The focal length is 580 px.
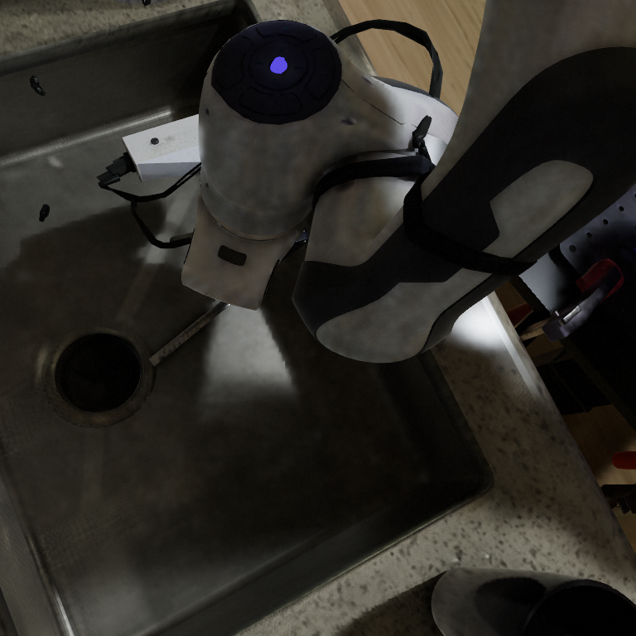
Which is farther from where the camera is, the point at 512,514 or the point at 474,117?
the point at 512,514

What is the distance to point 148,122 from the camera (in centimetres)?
68.1

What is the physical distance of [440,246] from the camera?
0.25 meters

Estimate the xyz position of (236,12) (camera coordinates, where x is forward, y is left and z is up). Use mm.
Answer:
(586, 83, 309)

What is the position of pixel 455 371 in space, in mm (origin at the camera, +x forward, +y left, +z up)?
(514, -122, -47)

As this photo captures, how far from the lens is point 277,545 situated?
0.60m

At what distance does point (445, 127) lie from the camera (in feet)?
1.18

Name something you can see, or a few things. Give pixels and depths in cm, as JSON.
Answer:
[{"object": "spoon", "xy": [206, 315], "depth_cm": 62.8}]

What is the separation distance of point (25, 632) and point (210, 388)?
0.27 m

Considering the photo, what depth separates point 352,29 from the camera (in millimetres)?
422

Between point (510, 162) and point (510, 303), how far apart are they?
137.8 cm

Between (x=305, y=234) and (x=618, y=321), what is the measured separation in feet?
1.02

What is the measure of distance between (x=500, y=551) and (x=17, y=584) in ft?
1.32

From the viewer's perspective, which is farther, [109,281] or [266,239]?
[109,281]

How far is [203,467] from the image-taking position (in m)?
0.60

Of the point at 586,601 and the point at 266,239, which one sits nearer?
the point at 586,601

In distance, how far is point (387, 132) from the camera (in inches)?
13.27

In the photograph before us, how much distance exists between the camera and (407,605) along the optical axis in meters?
0.46
